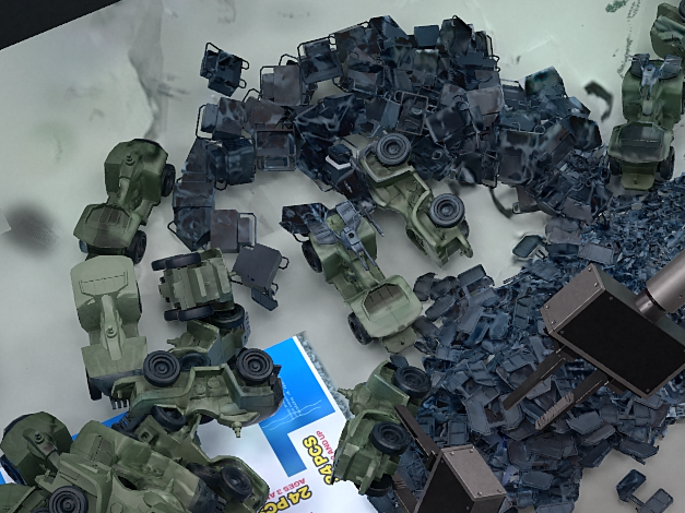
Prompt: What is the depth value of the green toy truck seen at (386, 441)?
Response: I'd say 257 cm.

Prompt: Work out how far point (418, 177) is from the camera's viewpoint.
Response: That's 298 cm.

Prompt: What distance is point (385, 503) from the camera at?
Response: Approximately 280 cm.

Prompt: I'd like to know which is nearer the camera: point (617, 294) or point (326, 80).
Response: Point (617, 294) is closer to the camera.

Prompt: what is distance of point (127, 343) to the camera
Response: I'd estimate 280 cm.

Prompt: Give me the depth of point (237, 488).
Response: About 268 cm from the camera.

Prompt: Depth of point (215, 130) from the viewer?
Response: Its depth is about 304 cm.

